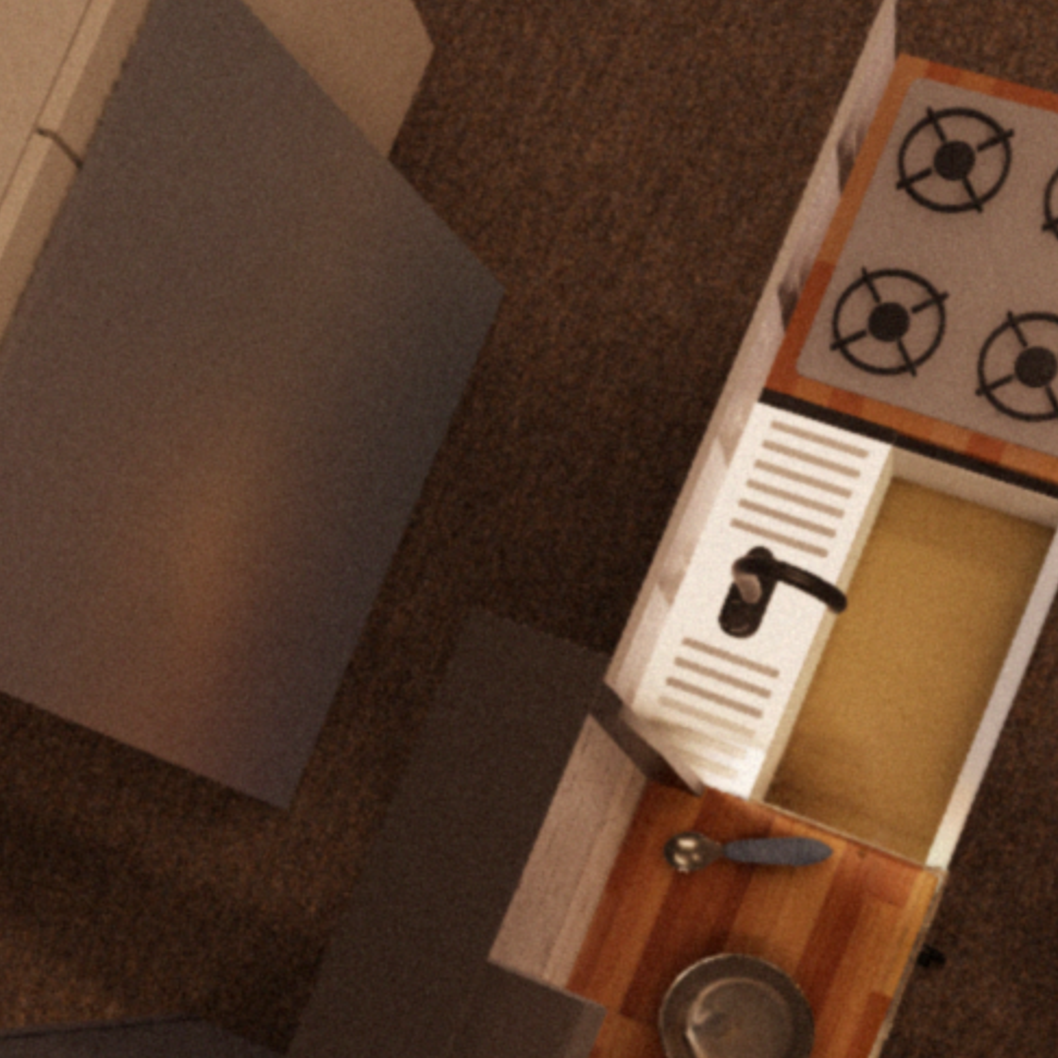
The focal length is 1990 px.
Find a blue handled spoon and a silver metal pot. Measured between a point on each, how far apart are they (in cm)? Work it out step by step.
Blue handled spoon: pixel (780, 850), depth ≈ 159.2 cm
Silver metal pot: pixel (723, 1039), depth ≈ 159.5 cm
Gap in the image plane ≈ 15.8 cm
Depth gap = 159.5 − 159.2 = 0.3 cm
Straight-line distance = √(gap in the image plane² + depth gap²) = √(15.8² + 0.3²) = 15.8 cm
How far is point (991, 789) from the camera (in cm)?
208.9
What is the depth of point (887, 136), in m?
1.695
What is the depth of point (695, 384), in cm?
224.7
